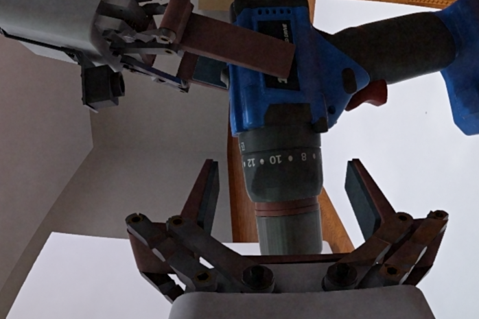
- sideways and vertical correction to aim the gripper at the blue power drill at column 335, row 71? Roughly is fine.
- right by 3 cm / up by 6 cm
- Camera distance of the blue power drill? Roughly is fine.
- 22 cm
